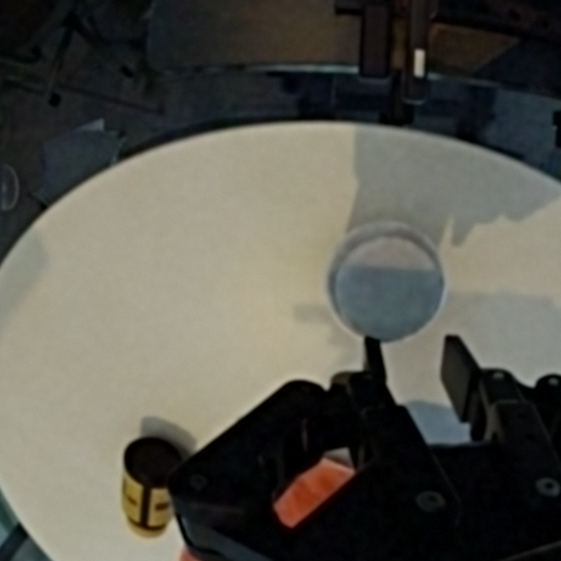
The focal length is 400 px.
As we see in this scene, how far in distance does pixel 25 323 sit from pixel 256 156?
0.260m

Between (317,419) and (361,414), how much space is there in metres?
0.016

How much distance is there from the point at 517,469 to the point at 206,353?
0.240 metres

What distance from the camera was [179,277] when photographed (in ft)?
0.885

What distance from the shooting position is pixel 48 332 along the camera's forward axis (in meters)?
0.309

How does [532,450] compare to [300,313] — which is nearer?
[532,450]

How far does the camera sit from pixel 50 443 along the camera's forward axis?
35.8 cm

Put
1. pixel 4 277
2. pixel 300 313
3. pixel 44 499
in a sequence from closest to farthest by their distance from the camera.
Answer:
pixel 300 313 < pixel 4 277 < pixel 44 499

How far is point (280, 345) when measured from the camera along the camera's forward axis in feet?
0.891

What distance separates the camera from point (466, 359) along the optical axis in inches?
5.17

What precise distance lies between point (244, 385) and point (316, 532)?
0.740 feet

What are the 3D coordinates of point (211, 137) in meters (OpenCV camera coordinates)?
(-0.045, -0.089, 0.238)

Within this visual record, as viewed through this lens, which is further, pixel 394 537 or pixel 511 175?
pixel 511 175

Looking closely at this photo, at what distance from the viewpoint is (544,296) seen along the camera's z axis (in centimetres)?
22.9

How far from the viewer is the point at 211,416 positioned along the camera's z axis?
0.301 meters

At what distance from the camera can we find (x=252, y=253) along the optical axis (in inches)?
10.05

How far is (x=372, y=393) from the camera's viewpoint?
110 millimetres

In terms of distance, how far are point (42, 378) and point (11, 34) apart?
3.467 feet

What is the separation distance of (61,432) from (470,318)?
1.278 ft

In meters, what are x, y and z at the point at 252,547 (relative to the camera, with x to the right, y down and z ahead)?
(-0.007, 0.054, 0.069)

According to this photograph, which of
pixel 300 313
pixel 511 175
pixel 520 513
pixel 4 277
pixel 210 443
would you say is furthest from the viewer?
pixel 4 277

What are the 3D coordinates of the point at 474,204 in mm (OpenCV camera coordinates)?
(119, -46, 221)
